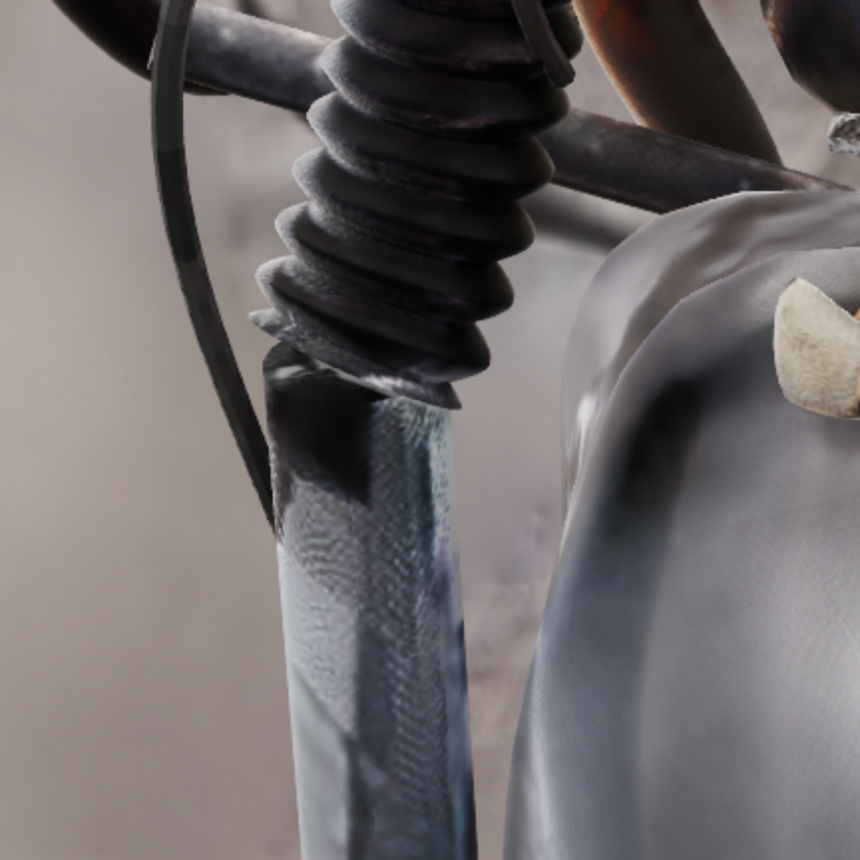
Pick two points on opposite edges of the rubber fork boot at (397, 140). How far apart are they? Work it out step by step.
Real span ≈ 5.6 cm
Edges: (306, 117), (551, 180)
Span in pixels = √((551 - 306)² + (180 - 117)²) = 253 px
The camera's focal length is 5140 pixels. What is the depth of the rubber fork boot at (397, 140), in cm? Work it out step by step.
Depth = focal length × real span / span in pixels = 5140 × 5.6 / 253 = 113.8 cm
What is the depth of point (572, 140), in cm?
162.3
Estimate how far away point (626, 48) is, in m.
1.638
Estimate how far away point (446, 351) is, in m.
1.133
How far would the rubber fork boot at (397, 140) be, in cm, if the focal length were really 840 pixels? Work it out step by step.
Depth = focal length × real span / span in pixels = 840 × 5.6 / 253 = 18.6 cm
